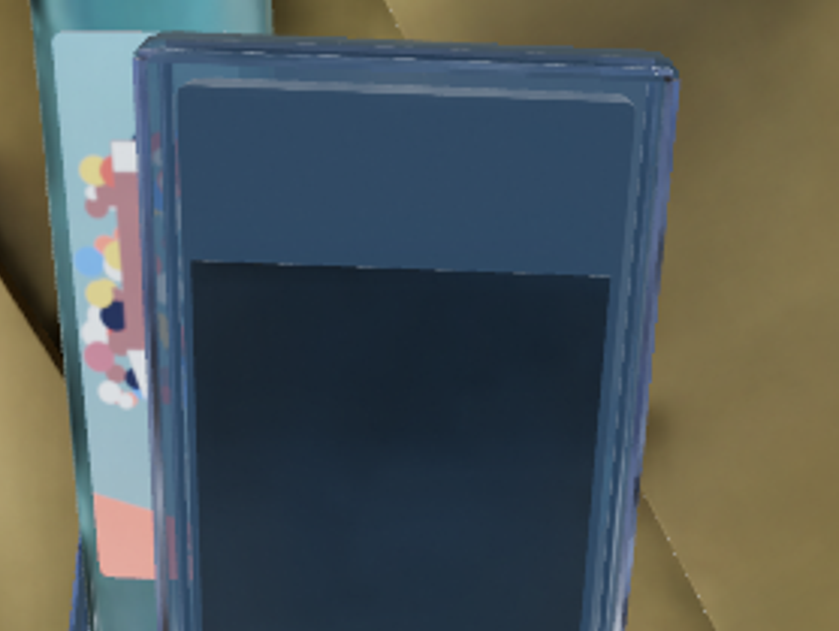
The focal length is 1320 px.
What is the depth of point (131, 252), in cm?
17.7
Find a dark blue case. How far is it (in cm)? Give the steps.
Pixel: (451, 538)
Edges: (150, 516), (636, 516)
Size in the image = 636 - 150 = 486 px
Physical size ≈ 3.0 cm
Distance from the camera = focal length × physical size / size in the image = 1320 × 3.0 / 486 = 8.1 cm
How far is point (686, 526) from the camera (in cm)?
19.9
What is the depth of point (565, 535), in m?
0.082
